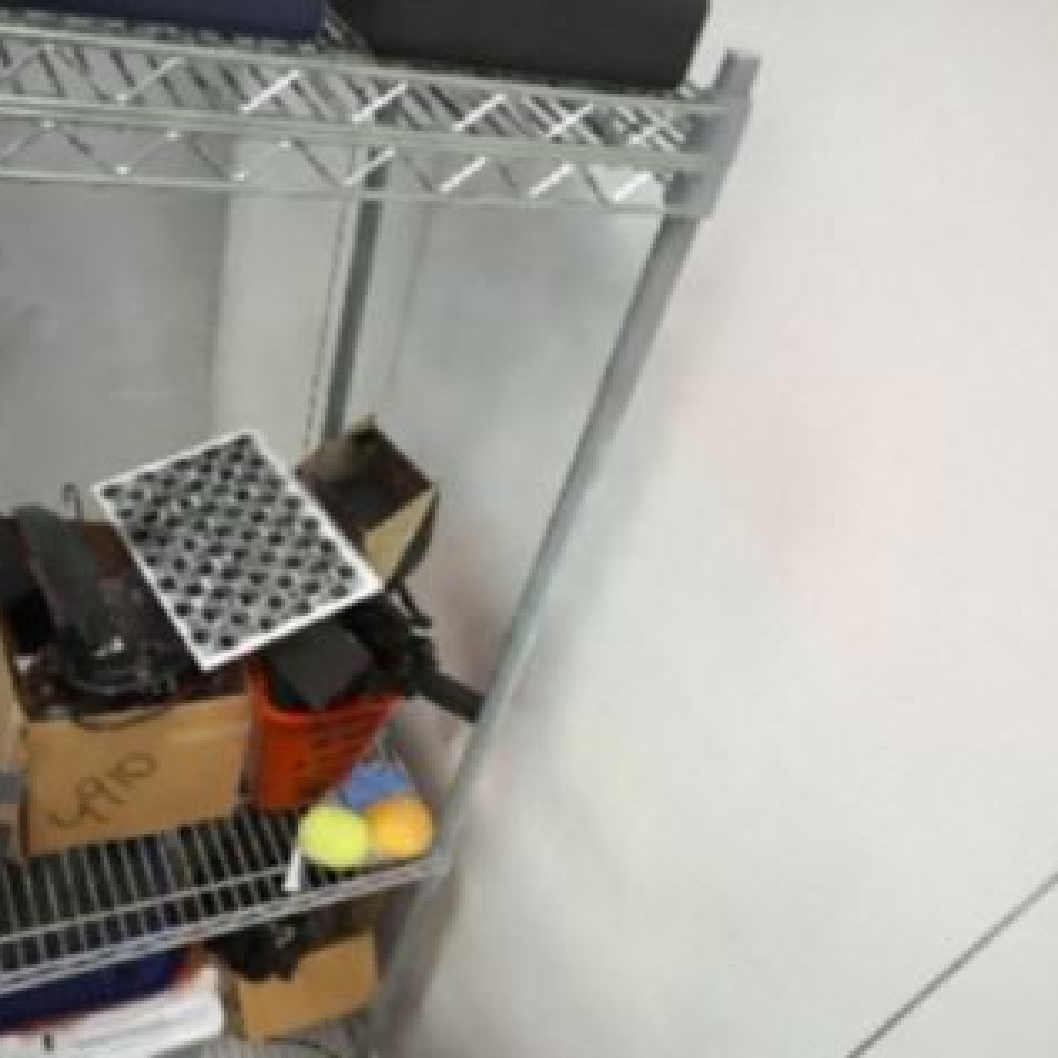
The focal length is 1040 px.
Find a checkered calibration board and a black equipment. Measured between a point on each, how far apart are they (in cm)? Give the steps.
Checkered calibration board: pixel (239, 513), depth ~ 111.9 cm
Black equipment: pixel (38, 624), depth ~ 102.4 cm
Gap in the image plane ~ 21.4 cm
Depth gap = 111.9 - 102.4 = 9.5 cm
Total distance = sqrt(gap in the image plane**2 + depth gap**2) = sqrt(21.4**2 + 9.5**2) = 23.4 cm
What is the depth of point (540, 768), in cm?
117.7
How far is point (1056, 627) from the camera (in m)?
0.631
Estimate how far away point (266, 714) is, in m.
1.065
